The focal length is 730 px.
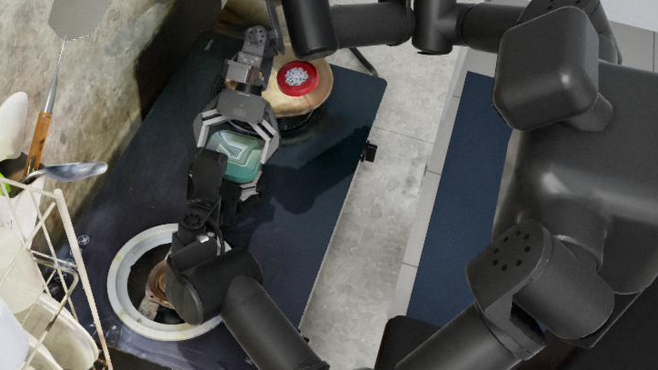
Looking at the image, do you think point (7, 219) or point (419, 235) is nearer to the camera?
point (7, 219)

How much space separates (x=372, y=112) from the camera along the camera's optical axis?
1443 mm

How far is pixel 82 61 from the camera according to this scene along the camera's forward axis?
1177 mm

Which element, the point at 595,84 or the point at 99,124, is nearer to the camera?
the point at 595,84

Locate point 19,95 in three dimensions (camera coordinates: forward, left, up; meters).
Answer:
(0.889, 0.384, 0.112)

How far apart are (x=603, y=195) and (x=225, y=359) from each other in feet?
1.898

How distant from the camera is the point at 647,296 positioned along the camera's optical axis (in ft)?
3.544

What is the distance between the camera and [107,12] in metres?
1.216

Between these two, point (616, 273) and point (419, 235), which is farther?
point (419, 235)

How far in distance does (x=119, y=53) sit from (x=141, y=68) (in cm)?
12.1

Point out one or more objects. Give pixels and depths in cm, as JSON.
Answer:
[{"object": "silver burner ring", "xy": [147, 235], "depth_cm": 120.6}, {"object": "wooden handled utensil", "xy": [84, 17], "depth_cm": 90.4}, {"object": "steel serving spoon", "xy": [80, 167], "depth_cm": 92.0}, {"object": "wire dish rack", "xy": [75, 248], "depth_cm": 80.4}]

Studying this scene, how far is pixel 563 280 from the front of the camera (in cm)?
81.9

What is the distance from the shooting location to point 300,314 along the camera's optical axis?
115.7 cm

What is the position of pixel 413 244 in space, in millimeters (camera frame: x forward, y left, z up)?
(2406, -271, -192)

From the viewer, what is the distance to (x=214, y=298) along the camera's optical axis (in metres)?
1.021

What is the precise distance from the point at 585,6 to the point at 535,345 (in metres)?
0.499

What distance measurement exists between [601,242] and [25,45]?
0.793m

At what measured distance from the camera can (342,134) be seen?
1.399m
